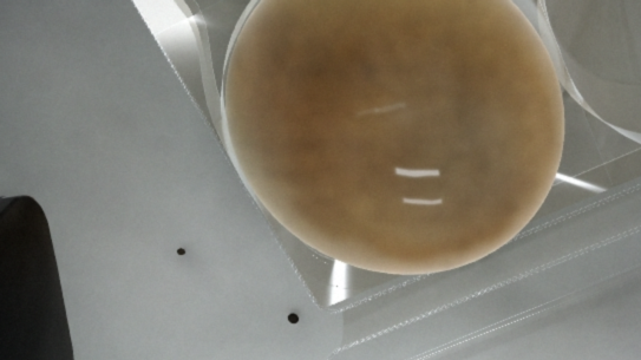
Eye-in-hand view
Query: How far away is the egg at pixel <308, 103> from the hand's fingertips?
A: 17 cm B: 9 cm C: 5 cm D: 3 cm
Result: D
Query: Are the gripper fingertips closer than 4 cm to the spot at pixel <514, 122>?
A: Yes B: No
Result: A
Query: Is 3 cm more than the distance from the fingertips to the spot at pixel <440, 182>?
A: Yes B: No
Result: A
